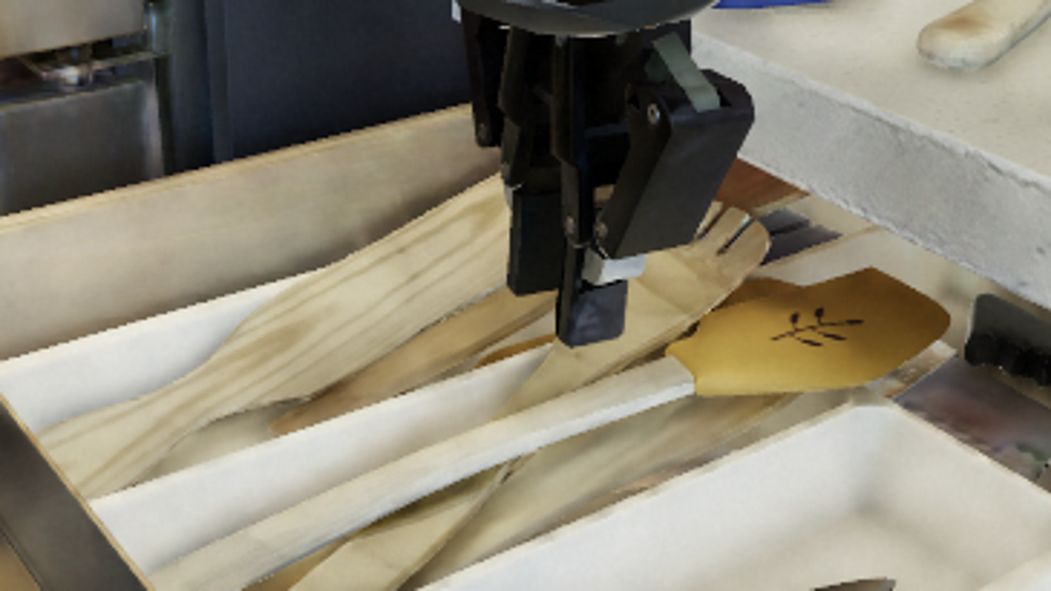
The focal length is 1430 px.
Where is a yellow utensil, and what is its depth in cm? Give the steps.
Pixel: (799, 338)
Edge pixels: (213, 542), (930, 300)
Apparent size = √((930 − 213)² + (542 − 300)²) = 757 px
Actual size ≈ 28.1 cm
Depth = focal length × actual size / apparent size = 1430 × 28.1 / 757 = 53.1 cm
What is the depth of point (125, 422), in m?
0.531
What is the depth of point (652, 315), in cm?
54.4
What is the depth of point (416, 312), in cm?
59.0
